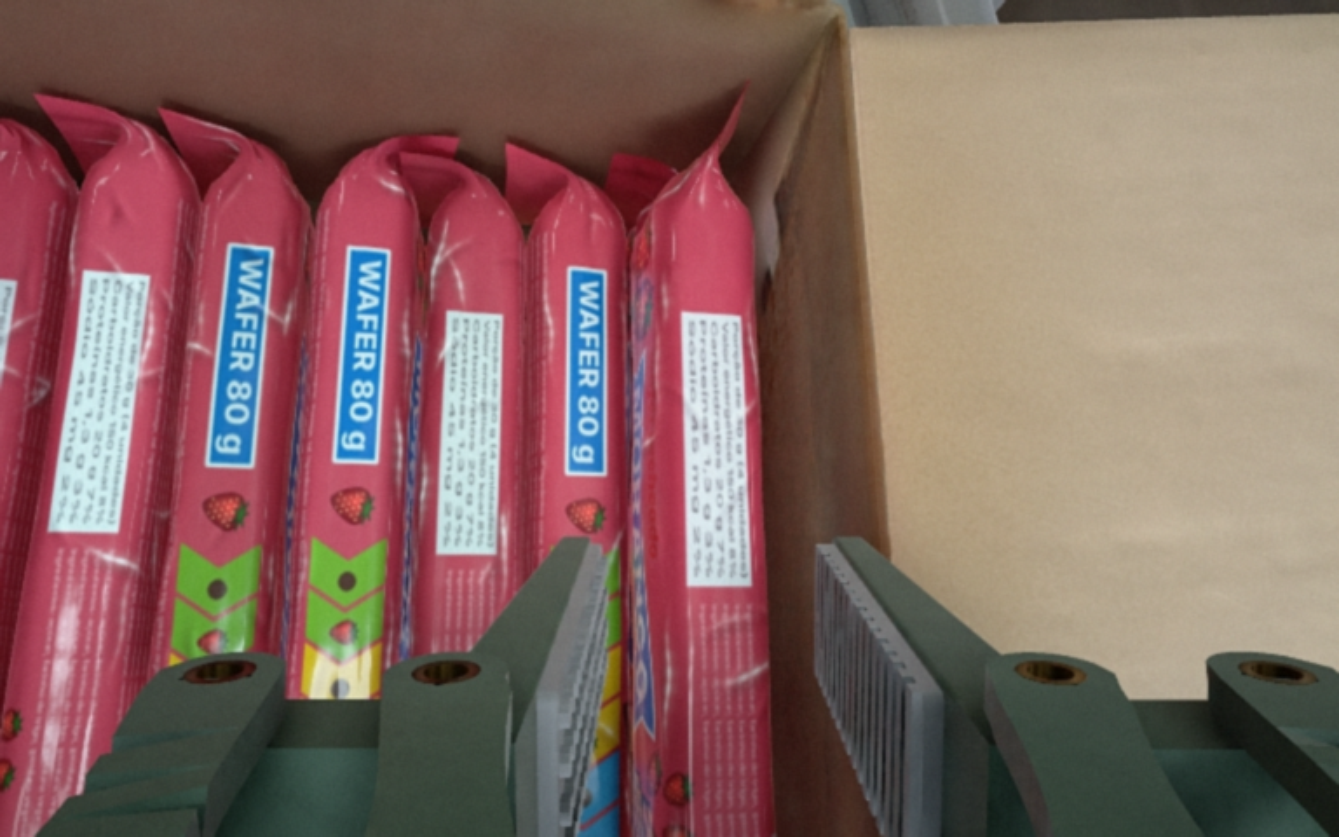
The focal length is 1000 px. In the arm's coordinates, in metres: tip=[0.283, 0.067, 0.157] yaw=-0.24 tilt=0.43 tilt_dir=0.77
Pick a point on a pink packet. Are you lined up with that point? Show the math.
Pink packet: at (684, 694)
Going straight down, the gripper lands at: (606, 635)
Error right in the image ≈ 0.011 m
Error up in the image ≈ -0.014 m
Image right, in the arm's axes = (cos(yaw), sin(yaw)) = (cos(-0.24), sin(-0.24)) = (0.971, -0.238)
Image up, in the arm's axes = (-sin(yaw), cos(yaw)) = (0.238, 0.971)
Move = error right * image right + error up * image up = 0.011 * (0.971, -0.238) + (-0.014) * (0.238, 0.971) = (0.007, -0.016) m
Goal = tip + move = (0.283, 0.067) + (0.007, -0.016) = (0.290, 0.051) m
Distance to move = sqrt(0.007^2 + (-0.016)^2) = 0.017 m
Lined up (within 0.02 m)? 0.017 < 0.02, so yes
